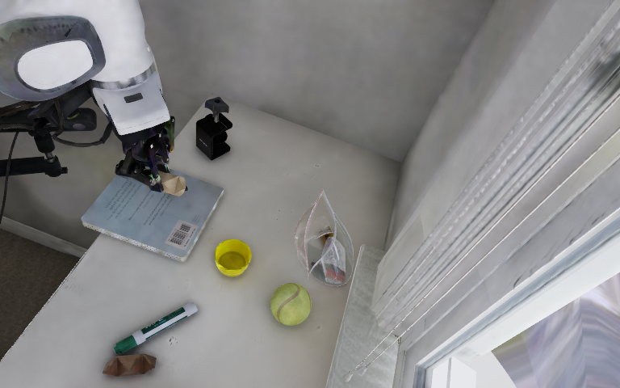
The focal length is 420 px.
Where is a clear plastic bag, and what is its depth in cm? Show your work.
Position in the image: (332, 272)
Edge pixels: (297, 253), (347, 231)
Size in the image = √((347 - 297)² + (253 - 231)²) = 55 px
Real size ≈ 9.4 cm
Depth = focal length × real size / size in the image = 420 × 9.4 / 55 = 71.8 cm
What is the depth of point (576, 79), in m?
0.30
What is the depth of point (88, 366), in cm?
56.9
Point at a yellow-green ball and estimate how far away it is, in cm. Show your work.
Position in the image: (292, 297)
Edge pixels: (276, 289), (305, 319)
Size in the image = √((305 - 276)² + (319 - 289)²) = 42 px
Real size ≈ 6.3 cm
Depth = focal length × real size / size in the image = 420 × 6.3 / 42 = 63.0 cm
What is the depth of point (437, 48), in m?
0.75
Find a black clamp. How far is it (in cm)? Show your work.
Position in the image: (207, 140)
Edge pixels: (196, 128), (229, 128)
Size in the image = 229 - 196 = 33 px
Real size ≈ 6.2 cm
Depth = focal length × real size / size in the image = 420 × 6.2 / 33 = 78.9 cm
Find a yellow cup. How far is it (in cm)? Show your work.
Position in the image: (229, 264)
Edge pixels: (214, 257), (251, 257)
Size in the image = 251 - 214 = 37 px
Real size ≈ 5.8 cm
Depth = focal length × real size / size in the image = 420 × 5.8 / 37 = 65.8 cm
